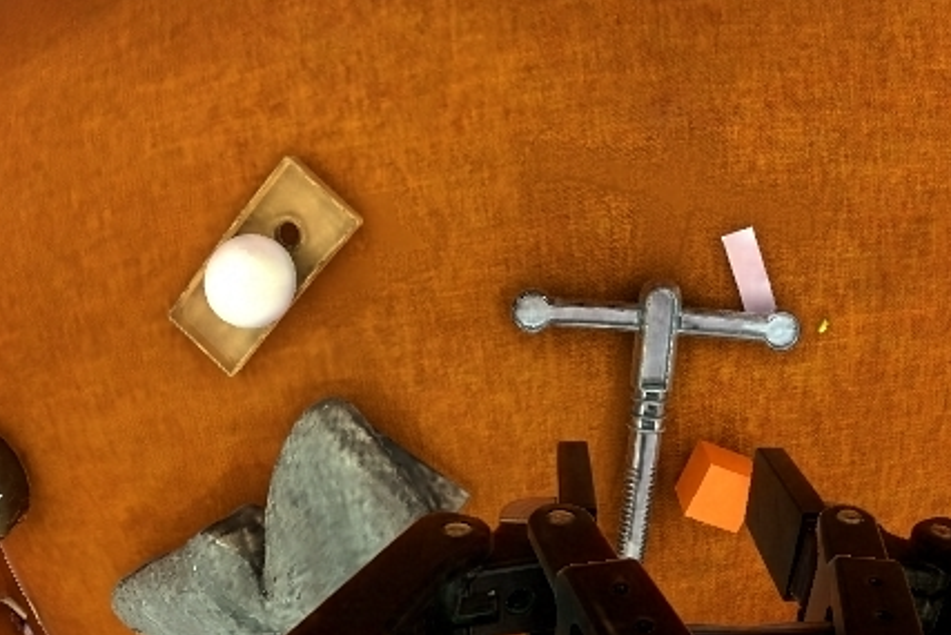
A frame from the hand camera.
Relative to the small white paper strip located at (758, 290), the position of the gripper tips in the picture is lower.
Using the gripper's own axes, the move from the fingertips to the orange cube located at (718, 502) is 40 mm to the right, 54 mm down and 94 mm forward.
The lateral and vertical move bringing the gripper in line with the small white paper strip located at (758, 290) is 55 mm to the right and 29 mm up.
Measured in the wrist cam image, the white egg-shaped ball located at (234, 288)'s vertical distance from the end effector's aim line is 36 mm up.
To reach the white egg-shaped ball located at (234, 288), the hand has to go left.
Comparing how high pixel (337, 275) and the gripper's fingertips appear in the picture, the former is higher.
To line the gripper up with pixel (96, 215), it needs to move 229 mm to the left.
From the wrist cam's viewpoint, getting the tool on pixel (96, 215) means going up.
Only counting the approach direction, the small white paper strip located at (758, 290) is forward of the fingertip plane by 116 mm.
